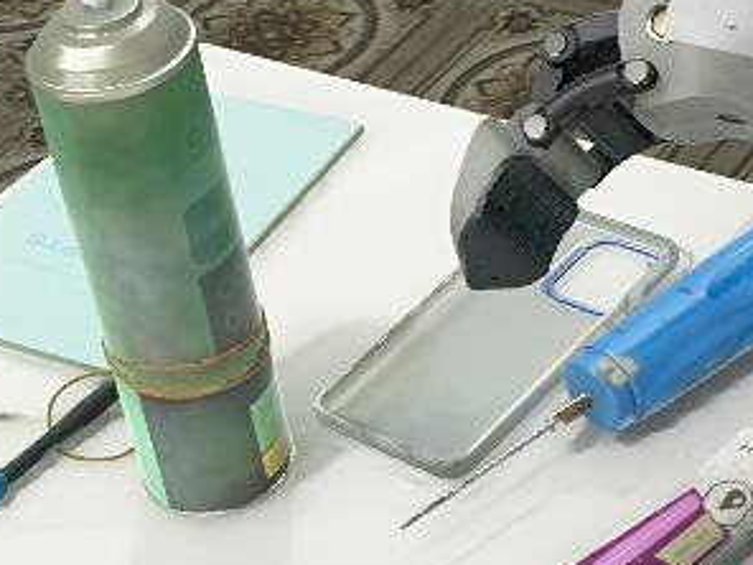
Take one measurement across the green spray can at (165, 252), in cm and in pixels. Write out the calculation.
Physical span ≈ 6.2 cm
Endpoints: (83, 272), (241, 234)
Span in pixels = √((241 - 83)² + (272 - 234)²) = 163 px
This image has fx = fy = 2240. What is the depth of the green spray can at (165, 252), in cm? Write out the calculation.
Distance from the camera = focal length × physical span / span in pixels = 2240 × 6.2 / 163 = 85.2 cm
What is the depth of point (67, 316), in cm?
103.1
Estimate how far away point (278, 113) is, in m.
1.139
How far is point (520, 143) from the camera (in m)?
0.655
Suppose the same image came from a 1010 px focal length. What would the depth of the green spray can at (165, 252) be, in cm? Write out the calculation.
Distance from the camera = focal length × physical span / span in pixels = 1010 × 6.2 / 163 = 38.4 cm
